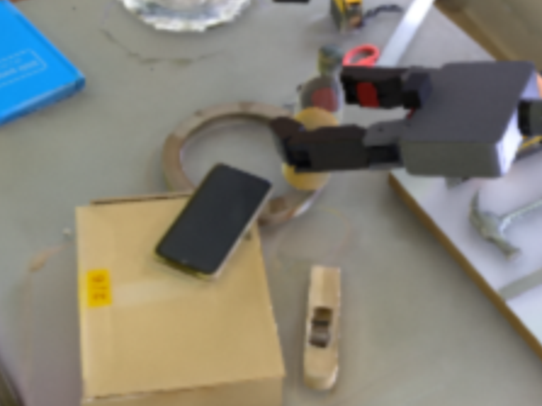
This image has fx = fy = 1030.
Checking: how far is the cardboard box at (x=134, y=351) from my camera right now?
~106.2 cm
How far does the flat brown ring at (x=181, y=134) lie from the point of view of this shot?
~134.5 cm
If I'm looking through this camera, how far away is the orange bottle at (x=324, y=93)?
~117.4 cm
